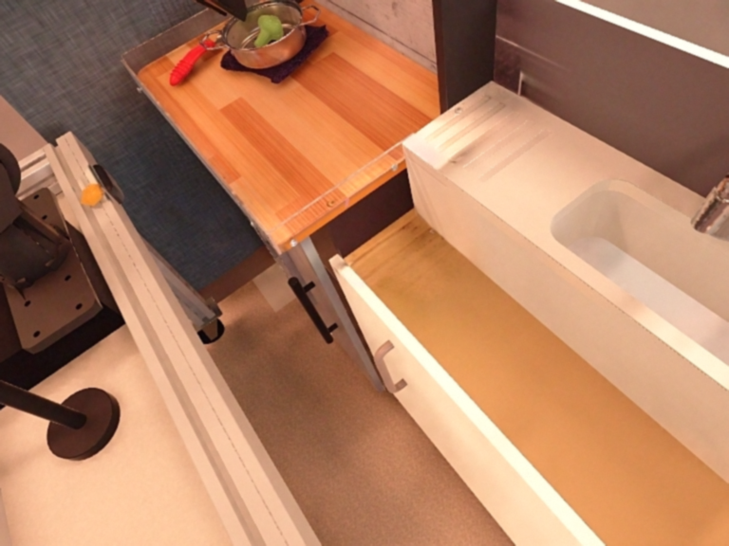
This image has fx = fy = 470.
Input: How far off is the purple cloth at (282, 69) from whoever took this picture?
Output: approx. 21.0 inches
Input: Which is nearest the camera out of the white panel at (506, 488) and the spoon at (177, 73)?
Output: the white panel
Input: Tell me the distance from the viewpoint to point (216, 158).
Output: approx. 19.2 inches
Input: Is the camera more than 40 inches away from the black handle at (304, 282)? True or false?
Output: false
